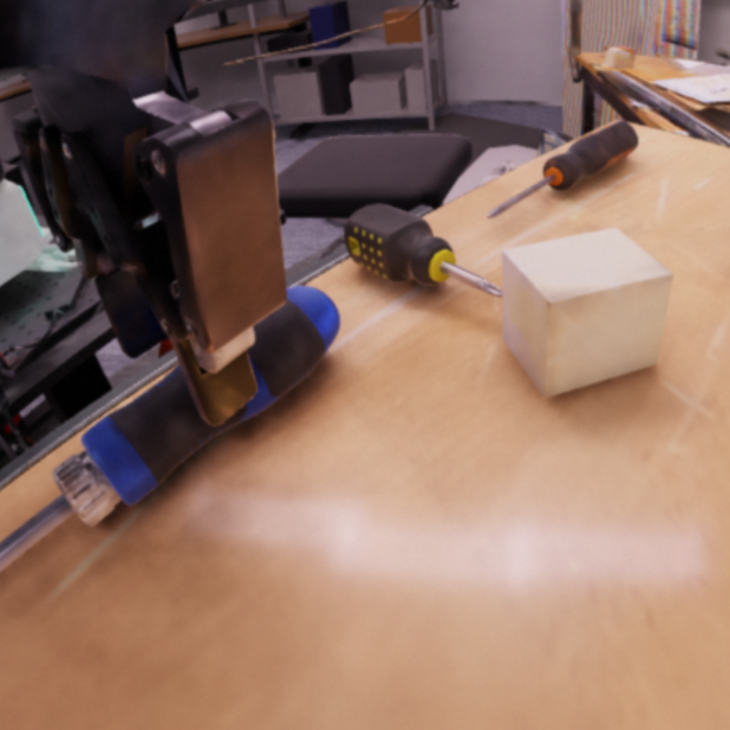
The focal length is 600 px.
From the viewpoint of this photo, the cream block @ (x=594, y=318) is 20.2 cm away.
The real-world distance between the cream block @ (x=594, y=318) and the spot at pixel (x=87, y=652) is approximately 20.6 cm.
A string stretched from the spot at pixel (x=276, y=655) to the spot at pixel (x=631, y=92) would measure 131.7 cm.
The camera sees the spot at pixel (x=87, y=652) at a depth of 16.4 cm.
The estimated distance from the spot at pixel (x=13, y=556) to the spot at pixel (x=484, y=379) is 19.0 cm.
Seen from the camera, the spot at pixel (x=148, y=489) lies at a depth of 20.3 cm.
Relative to the camera, the spot at pixel (x=276, y=655) sits at a depth of 15.7 cm.
